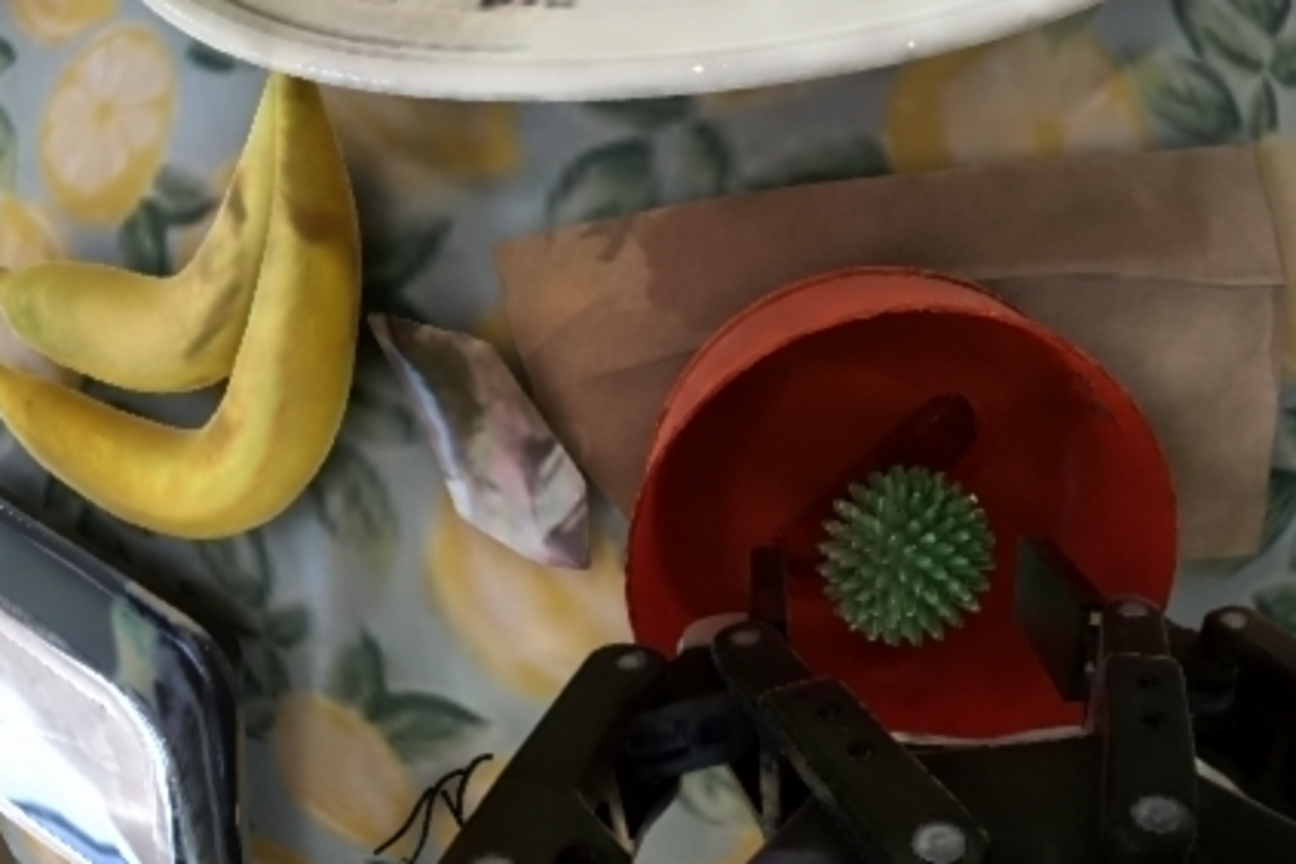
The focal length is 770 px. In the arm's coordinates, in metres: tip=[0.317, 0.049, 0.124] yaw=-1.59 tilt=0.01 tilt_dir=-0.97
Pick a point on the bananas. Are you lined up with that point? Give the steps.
Bananas: at (160, 338)
Where the gripper would land: (880, 527)
Gap right in the image ≈ -0.196 m
Gap up in the image ≈ 0.070 m
Image right, in the arm's axes = (cos(yaw), sin(yaw)) = (cos(-1.59), sin(-1.59)) = (-0.019, -1.000)
Image up, in the arm's axes = (-sin(yaw), cos(yaw)) = (1.000, -0.019)
Move = gap right · image right + gap up · image up = -0.196 · (-0.019, -1.000) + 0.070 · (1.000, -0.019) = (0.074, 0.195) m
New position = tip + move = (0.317, 0.049) + (0.074, 0.195) = (0.391, 0.244) m
Length of the move = √(0.074² + 0.195²) = 0.209 m
Lined up (within 0.02 m)? 0.209 ≥ 0.02, so no
